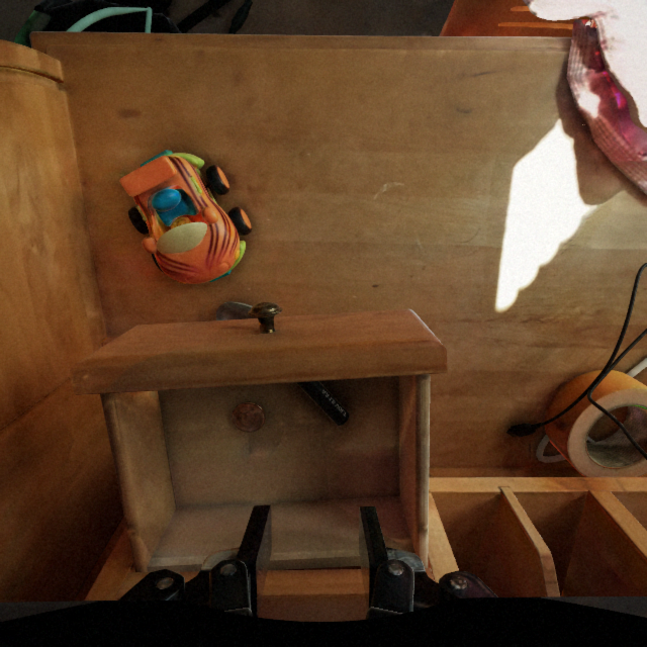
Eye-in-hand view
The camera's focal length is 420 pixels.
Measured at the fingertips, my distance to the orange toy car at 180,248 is 27.5 centimeters.
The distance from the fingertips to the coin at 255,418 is 13.4 centimeters.
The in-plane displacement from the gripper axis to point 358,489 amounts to 3.1 centimeters to the right and 5.7 centimeters down.
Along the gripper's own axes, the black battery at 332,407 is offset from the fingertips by 1.0 centimeters to the right, 1.8 centimeters up and 11.2 centimeters forward.
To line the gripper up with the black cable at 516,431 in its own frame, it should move 23.1 centimeters to the right and 7.0 centimeters down.
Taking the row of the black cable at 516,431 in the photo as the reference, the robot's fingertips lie below it.
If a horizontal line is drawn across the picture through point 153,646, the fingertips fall above it.
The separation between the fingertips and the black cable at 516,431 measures 39.0 centimeters.
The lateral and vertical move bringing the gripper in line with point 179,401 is 10.1 centimeters to the left and 1.8 centimeters up.
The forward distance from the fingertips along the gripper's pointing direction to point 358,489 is 14.1 centimeters.
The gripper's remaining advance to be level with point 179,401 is 12.7 centimeters.
